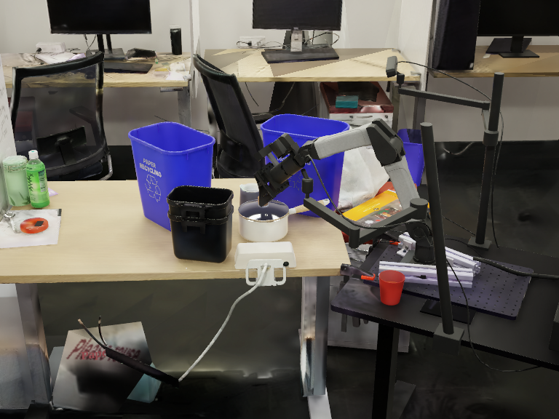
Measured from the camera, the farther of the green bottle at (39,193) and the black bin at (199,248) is the green bottle.
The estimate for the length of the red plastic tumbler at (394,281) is 10 cm.
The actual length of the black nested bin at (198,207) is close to 20 cm.
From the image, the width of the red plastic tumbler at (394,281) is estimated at 7 cm.
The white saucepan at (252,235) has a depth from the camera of 239 cm.
